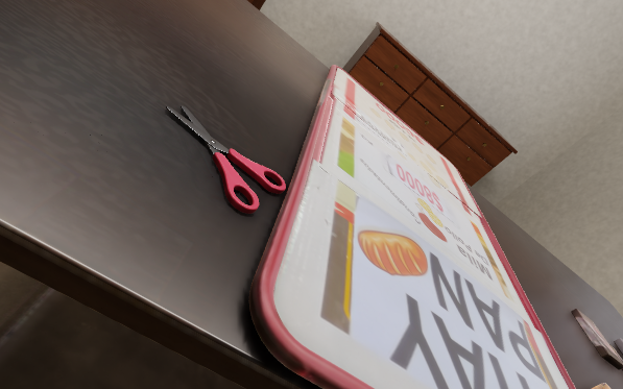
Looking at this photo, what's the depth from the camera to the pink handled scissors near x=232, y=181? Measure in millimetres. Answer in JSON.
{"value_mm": 315}
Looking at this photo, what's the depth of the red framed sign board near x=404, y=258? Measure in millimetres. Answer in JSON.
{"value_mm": 412}
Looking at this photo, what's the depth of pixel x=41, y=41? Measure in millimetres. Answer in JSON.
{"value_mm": 294}
